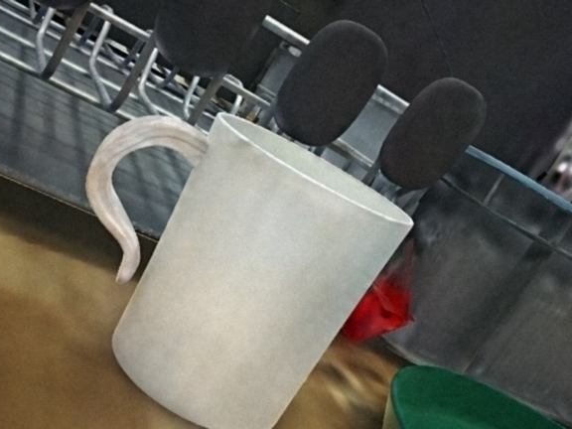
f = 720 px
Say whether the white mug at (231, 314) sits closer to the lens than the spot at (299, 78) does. Yes
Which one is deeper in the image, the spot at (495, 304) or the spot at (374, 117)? It would be the spot at (374, 117).
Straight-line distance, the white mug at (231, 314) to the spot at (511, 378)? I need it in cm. That's roughly 27.5cm.
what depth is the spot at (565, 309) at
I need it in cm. Its depth is about 41.9cm.
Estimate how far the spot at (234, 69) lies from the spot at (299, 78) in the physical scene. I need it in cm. approx 34.2cm
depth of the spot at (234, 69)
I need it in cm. It's about 64.3cm away.
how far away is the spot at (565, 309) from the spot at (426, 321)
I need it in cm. My estimate is 8.9cm.
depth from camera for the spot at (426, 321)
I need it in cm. Approximately 39.4cm.
